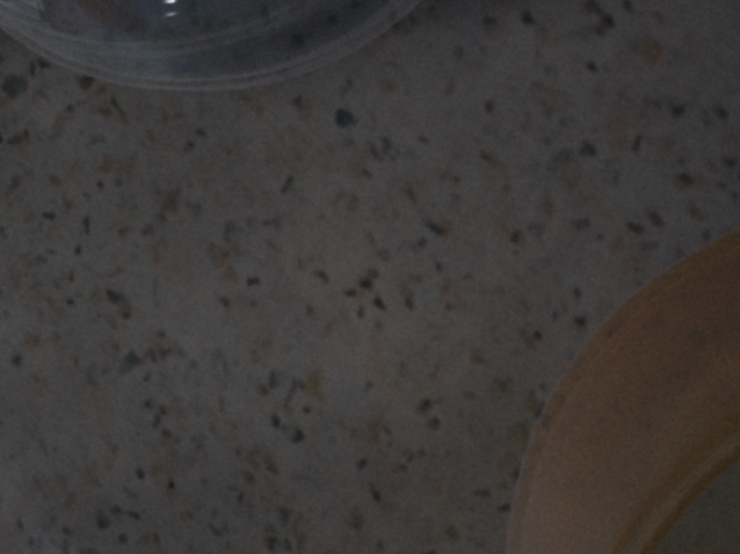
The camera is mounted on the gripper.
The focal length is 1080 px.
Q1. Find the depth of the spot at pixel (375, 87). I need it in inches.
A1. 7.1

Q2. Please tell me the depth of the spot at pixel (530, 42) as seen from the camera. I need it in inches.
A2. 6.8

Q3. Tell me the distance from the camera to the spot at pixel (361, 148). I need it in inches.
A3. 7.1

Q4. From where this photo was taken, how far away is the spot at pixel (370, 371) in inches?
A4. 7.1

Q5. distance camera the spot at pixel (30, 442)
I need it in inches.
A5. 7.8

